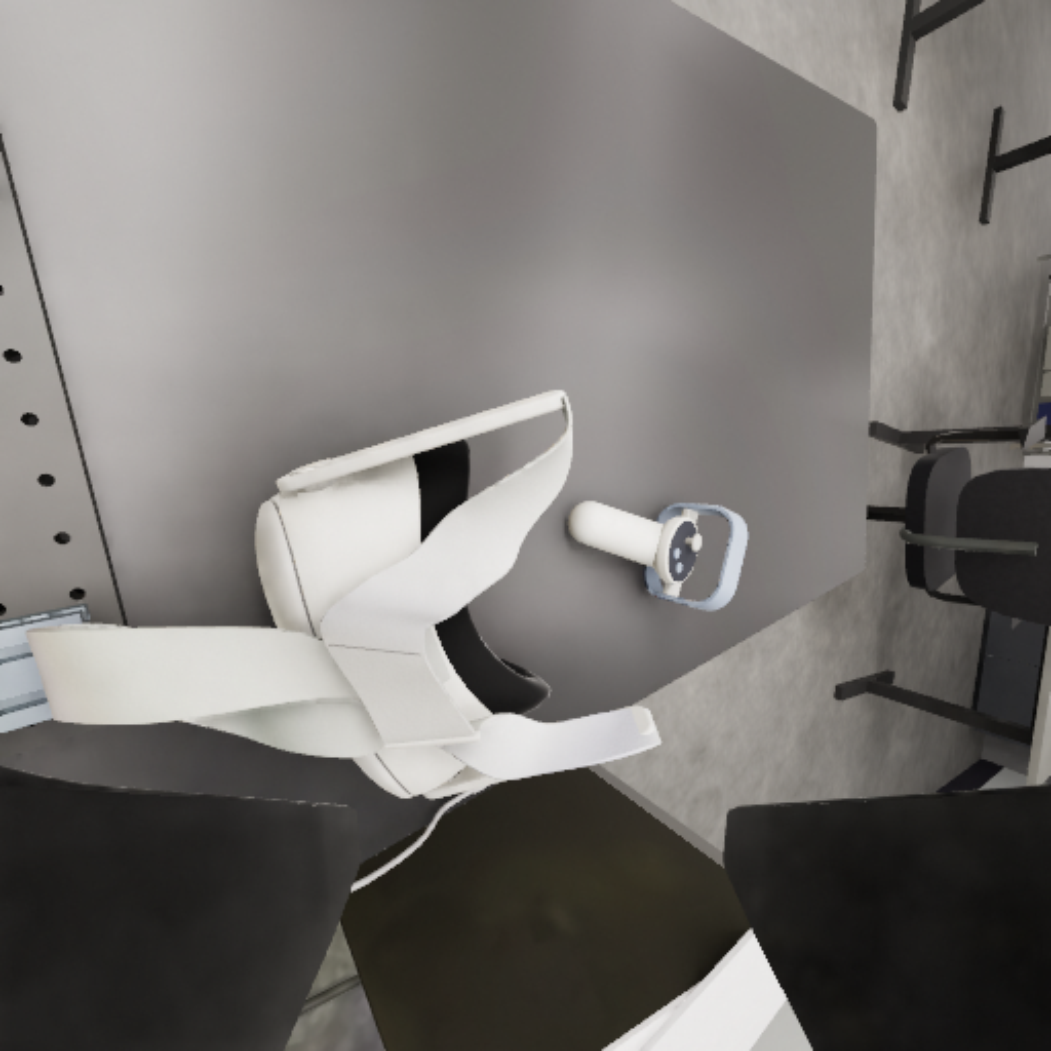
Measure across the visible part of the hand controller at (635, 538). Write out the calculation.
Actual size: about 13.9 cm
Opposite edges: (568, 522), (740, 565)
Apparent size = sqrt((740 - 568)^2 + (565 - 522)^2) = 177 px
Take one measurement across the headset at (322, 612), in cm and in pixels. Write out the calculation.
Actual size: about 14.6 cm
Opposite edges: (285, 474), (366, 773)
Apparent size = sqrt((366 - 285)^2 + (773 - 474)^2) = 310 px
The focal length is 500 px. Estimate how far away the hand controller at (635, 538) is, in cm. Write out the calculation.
Distance = focal length * actual size / apparent size = 500 * 13.9 / 177 = 39.3 cm
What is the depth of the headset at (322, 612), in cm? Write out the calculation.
Distance = focal length * actual size / apparent size = 500 * 14.6 / 310 = 23.5 cm
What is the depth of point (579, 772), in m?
1.150
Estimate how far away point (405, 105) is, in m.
0.289
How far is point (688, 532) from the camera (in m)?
0.407
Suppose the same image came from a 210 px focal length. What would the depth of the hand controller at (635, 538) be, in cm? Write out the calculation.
Distance = focal length * actual size / apparent size = 210 * 13.9 / 177 = 16.5 cm
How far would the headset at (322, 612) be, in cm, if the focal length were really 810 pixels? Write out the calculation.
Distance = focal length * actual size / apparent size = 810 * 14.6 / 310 = 38.1 cm
